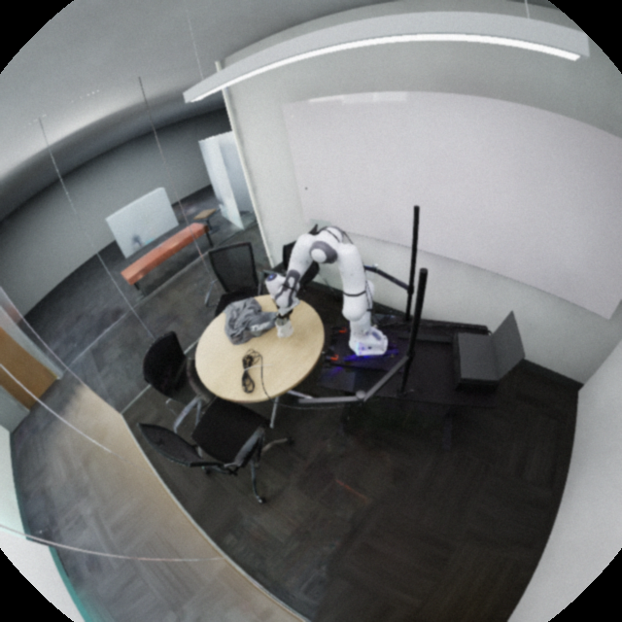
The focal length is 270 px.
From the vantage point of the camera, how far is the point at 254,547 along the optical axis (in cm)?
134.4

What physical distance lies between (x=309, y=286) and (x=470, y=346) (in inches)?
89.71

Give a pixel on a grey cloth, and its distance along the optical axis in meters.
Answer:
(257, 322), 1.844 meters

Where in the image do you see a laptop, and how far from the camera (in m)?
(500, 348), 1.202 m

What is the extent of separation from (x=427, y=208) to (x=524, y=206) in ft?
2.359

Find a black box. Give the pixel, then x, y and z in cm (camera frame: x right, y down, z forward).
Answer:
[485, 388], at (91.4, 40.5, 116.9)

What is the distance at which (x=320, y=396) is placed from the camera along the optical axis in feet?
7.294

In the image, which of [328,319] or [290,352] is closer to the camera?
[290,352]

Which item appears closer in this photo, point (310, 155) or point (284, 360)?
point (284, 360)

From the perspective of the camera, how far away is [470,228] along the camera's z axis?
63.64 inches

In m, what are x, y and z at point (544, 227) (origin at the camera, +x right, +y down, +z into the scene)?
(1.511, -0.537, 1.221)

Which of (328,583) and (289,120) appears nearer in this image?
(328,583)

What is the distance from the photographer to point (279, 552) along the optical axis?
130.9 centimetres

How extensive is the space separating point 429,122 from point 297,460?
2539 millimetres

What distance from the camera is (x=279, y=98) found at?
5.962 ft

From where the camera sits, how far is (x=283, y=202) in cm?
267.3

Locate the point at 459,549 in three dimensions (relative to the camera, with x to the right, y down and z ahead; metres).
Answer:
(0.985, 1.586, 1.092)

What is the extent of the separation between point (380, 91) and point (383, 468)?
2647mm

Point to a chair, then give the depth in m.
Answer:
(238, 435), 1.521 m

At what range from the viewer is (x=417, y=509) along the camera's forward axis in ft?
4.572

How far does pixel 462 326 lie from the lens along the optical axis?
1.515 metres
